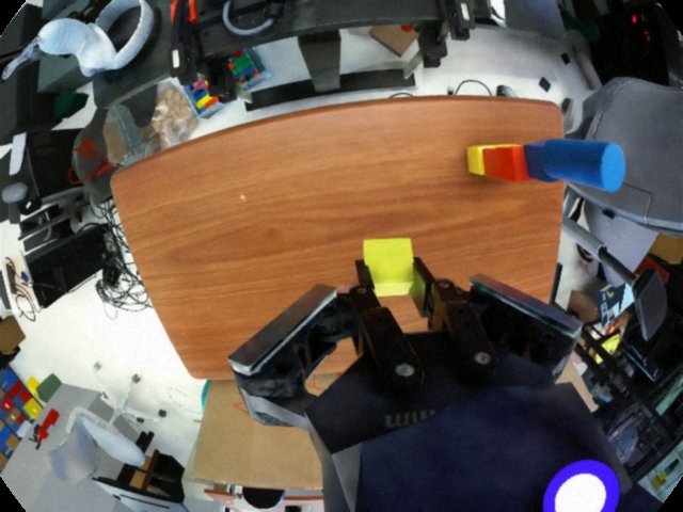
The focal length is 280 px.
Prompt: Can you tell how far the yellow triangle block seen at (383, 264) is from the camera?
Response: roughly 16.1 cm

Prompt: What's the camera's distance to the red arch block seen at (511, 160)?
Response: roughly 19.4 cm

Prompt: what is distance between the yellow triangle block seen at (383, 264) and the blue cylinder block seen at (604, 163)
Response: roughly 15.0 cm

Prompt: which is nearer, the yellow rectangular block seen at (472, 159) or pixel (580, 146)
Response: pixel (580, 146)

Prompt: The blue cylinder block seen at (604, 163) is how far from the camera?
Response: roughly 10.3 cm

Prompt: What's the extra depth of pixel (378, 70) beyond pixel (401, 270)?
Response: roughly 65.2 cm

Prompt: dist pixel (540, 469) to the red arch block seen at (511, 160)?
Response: roughly 23.1 cm

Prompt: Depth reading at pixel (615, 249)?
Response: roughly 55.1 cm

